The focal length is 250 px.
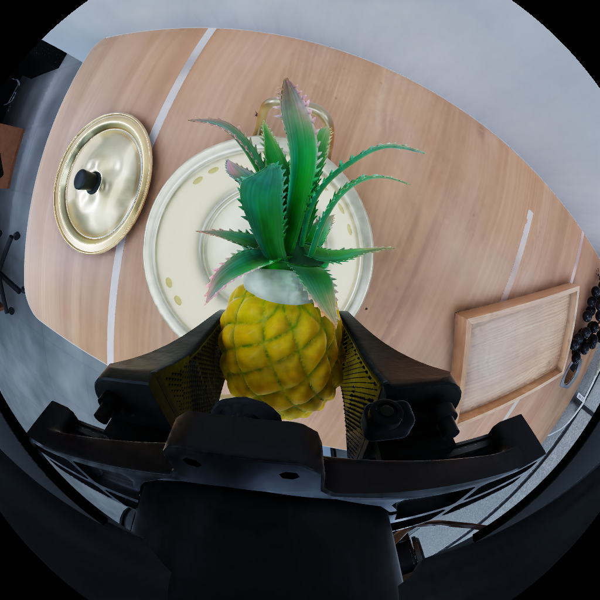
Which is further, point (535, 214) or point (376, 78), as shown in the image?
point (535, 214)

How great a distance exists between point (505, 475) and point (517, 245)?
0.309 m

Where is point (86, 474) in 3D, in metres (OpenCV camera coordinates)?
(-0.058, 0.048, 0.039)

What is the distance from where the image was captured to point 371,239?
0.160 meters

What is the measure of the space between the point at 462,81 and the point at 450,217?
14.9 cm

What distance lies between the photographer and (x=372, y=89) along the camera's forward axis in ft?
0.613

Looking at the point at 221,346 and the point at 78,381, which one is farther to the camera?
the point at 78,381

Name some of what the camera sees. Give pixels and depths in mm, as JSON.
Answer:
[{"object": "golden pot lid", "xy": [98, 203], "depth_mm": 201}, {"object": "yellow pineapple", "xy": [290, 374], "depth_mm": 81}, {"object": "wooden tray", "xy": [490, 358], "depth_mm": 252}]

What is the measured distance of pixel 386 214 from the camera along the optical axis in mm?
221

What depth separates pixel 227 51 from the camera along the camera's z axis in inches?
6.74

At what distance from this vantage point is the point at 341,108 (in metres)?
0.194

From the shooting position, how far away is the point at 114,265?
0.229 metres

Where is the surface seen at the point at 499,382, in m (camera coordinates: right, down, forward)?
(0.279, 0.116, 0.264)

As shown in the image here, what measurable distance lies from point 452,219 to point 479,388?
0.221 m

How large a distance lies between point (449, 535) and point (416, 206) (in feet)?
2.937

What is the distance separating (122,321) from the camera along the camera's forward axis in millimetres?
246

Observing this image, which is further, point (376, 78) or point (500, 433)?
point (376, 78)

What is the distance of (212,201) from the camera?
0.207 m
